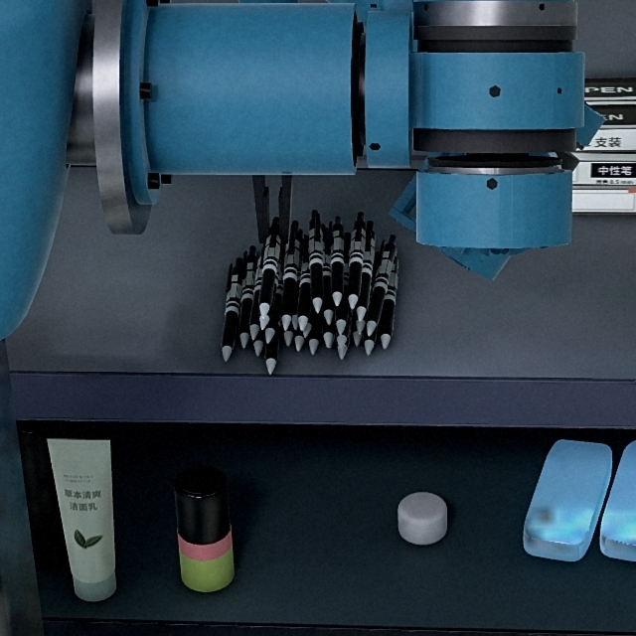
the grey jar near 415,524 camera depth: 2.3 metres
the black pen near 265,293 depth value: 2.0 metres
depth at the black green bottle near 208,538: 2.2 metres
